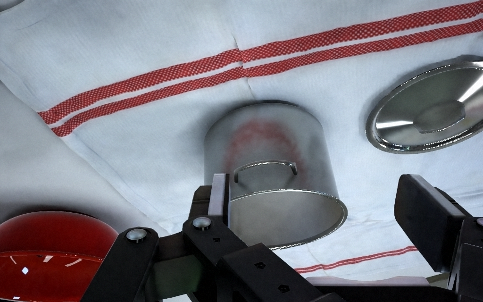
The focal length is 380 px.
For the surface at [144, 129] versus the surface at [327, 109], the item nearer the tool tip is the surface at [327, 109].
Seen from the gripper's frame, the fingertips reach the surface at [152, 112] by moving 8.8 cm left, 0.9 cm up and 9.4 cm forward.
